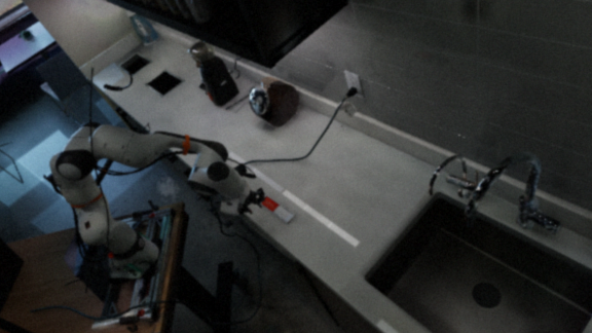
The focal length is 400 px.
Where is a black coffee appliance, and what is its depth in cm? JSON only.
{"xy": [226, 88], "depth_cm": 212.0}
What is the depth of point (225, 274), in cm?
235.5
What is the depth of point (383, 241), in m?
1.344
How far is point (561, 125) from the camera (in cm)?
98.0
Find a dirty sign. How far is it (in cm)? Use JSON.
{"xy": [272, 208], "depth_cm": 158.6}
